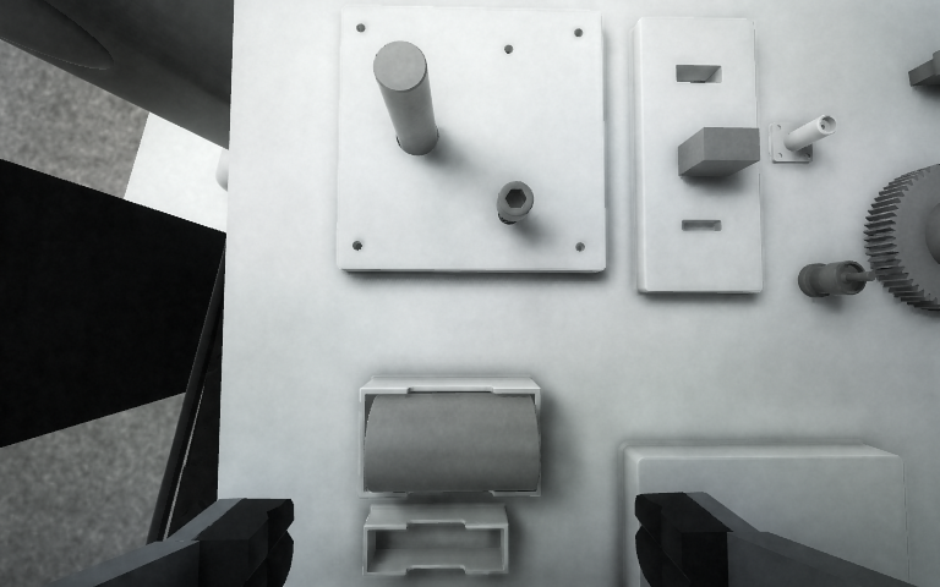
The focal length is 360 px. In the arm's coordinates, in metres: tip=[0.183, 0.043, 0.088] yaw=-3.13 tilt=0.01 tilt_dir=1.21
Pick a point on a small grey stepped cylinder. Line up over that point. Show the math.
Small grey stepped cylinder: pixel (816, 273)
Where the gripper would land: (465, 461)
Offset right in the picture: about 0.147 m
Offset up in the picture: about 0.064 m
Picture right, in the arm's axes = (cos(yaw), sin(yaw)) = (cos(-3.13), sin(-3.13)) = (-1.000, -0.012)
Picture up, in the arm's axes = (-sin(yaw), cos(yaw)) = (0.012, -1.000)
Move = offset right * picture right + offset up * picture up = 0.147 * (-1.000, -0.012) + 0.064 * (0.012, -1.000) = (-0.146, -0.066) m
Goal = tip + move = (0.183, 0.043) + (-0.146, -0.066) = (0.037, -0.023) m
Length of the move = sqrt((-0.146)^2 + (-0.066)^2) = 0.160 m
Lined up before the move (within 0.02 m)? 0.160 >= 0.02, so no
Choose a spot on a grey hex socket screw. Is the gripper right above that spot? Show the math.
Grey hex socket screw: pixel (512, 199)
Where the gripper would land: (465, 461)
Offset right in the picture: about 0.017 m
Offset up in the picture: about 0.089 m
Picture right, in the arm's axes = (cos(yaw), sin(yaw)) = (cos(-3.13), sin(-3.13)) = (-1.000, -0.012)
Picture up, in the arm's axes = (-sin(yaw), cos(yaw)) = (0.012, -1.000)
Move = offset right * picture right + offset up * picture up = 0.017 * (-1.000, -0.012) + 0.089 * (0.012, -1.000) = (-0.016, -0.089) m
Goal = tip + move = (0.183, 0.043) + (-0.016, -0.089) = (0.167, -0.046) m
Length of the move = sqrt((-0.016)^2 + (-0.089)^2) = 0.090 m
Lined up (within 0.02 m)? 0.090 >= 0.02, so no
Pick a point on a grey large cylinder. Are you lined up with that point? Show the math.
Grey large cylinder: pixel (395, 459)
Where the gripper would land: (465, 461)
Offset right in the picture: about -0.022 m
Offset up in the picture: about 0.001 m
Picture right, in the arm's axes = (cos(yaw), sin(yaw)) = (cos(-3.13), sin(-3.13)) = (-1.000, -0.012)
Picture up, in the arm's axes = (-sin(yaw), cos(yaw)) = (0.012, -1.000)
Move = offset right * picture right + offset up * picture up = -0.022 * (-1.000, -0.012) + 0.001 * (0.012, -1.000) = (0.022, -0.001) m
Goal = tip + move = (0.183, 0.043) + (0.022, -0.001) = (0.205, 0.042) m
Length of the move = sqrt(0.022^2 + (-0.001)^2) = 0.022 m
Lined up (within 0.02 m)? 0.022 >= 0.02, so no
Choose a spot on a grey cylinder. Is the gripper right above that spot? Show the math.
Grey cylinder: pixel (394, 75)
Where the gripper would land: (465, 461)
Offset right in the picture: about -0.021 m
Offset up in the picture: about 0.117 m
Picture right, in the arm's axes = (cos(yaw), sin(yaw)) = (cos(-3.13), sin(-3.13)) = (-1.000, -0.012)
Picture up, in the arm's axes = (-sin(yaw), cos(yaw)) = (0.012, -1.000)
Move = offset right * picture right + offset up * picture up = -0.021 * (-1.000, -0.012) + 0.117 * (0.012, -1.000) = (0.022, -0.117) m
Goal = tip + move = (0.183, 0.043) + (0.022, -0.117) = (0.205, -0.074) m
Length of the move = sqrt(0.022^2 + (-0.117)^2) = 0.119 m
Lined up (within 0.02 m)? 0.119 >= 0.02, so no
